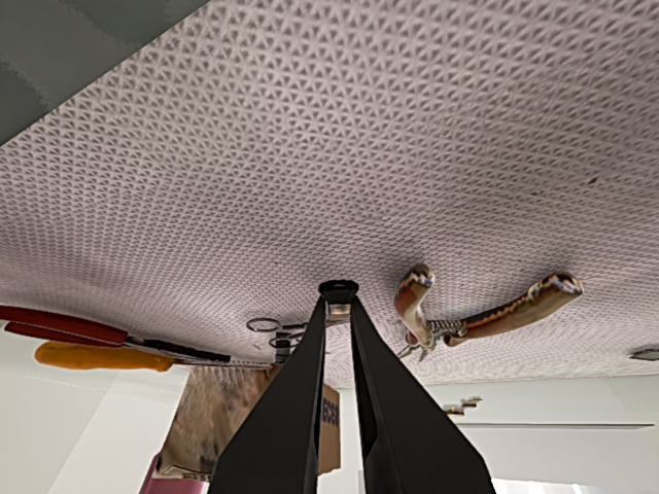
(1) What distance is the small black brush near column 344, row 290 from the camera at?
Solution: It's about 10.4 centimeters away.
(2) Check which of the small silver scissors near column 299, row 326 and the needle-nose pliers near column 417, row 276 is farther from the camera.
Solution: The farther one is the small silver scissors.
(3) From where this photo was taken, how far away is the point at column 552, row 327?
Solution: Approximately 16.0 centimeters.
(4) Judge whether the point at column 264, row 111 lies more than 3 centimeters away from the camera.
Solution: Yes
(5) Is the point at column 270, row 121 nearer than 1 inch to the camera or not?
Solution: No
